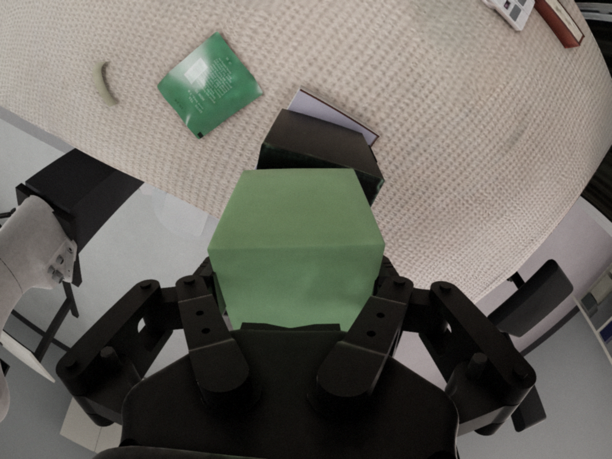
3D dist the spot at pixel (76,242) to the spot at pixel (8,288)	0.179m
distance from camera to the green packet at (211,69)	0.237m
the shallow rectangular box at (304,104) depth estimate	0.235m
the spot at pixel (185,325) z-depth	0.067m
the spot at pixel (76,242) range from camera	0.388m
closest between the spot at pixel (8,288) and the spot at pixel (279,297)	The spot at pixel (279,297)
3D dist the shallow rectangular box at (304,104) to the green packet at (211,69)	0.111m
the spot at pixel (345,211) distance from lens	0.116m
